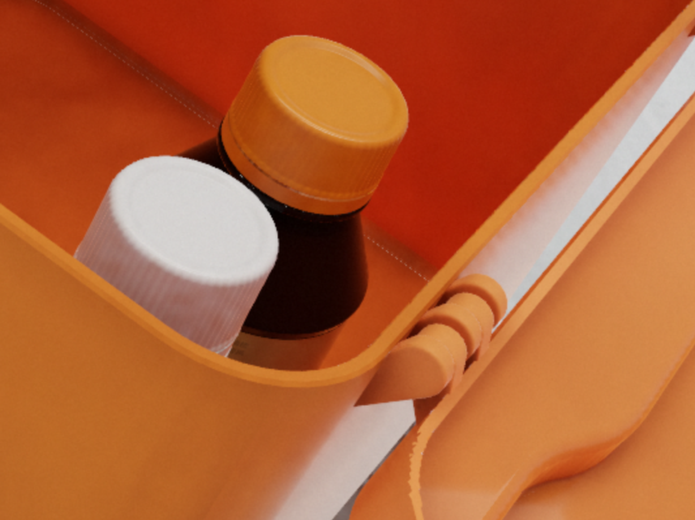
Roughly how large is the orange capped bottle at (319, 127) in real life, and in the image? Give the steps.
Real size ≈ 2.8 cm
Edges: (242, 86), (388, 163)
Size in pixels = √((388 − 242)² + (163 − 86)²) = 165 px
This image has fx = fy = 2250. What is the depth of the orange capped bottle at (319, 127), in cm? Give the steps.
Distance = focal length × real size / size in pixels = 2250 × 2.8 / 165 = 38.2 cm
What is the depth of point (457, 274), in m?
0.32
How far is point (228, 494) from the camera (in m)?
0.30
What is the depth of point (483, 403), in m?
0.33
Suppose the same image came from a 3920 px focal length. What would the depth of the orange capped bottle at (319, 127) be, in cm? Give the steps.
Distance = focal length × real size / size in pixels = 3920 × 2.8 / 165 = 66.5 cm
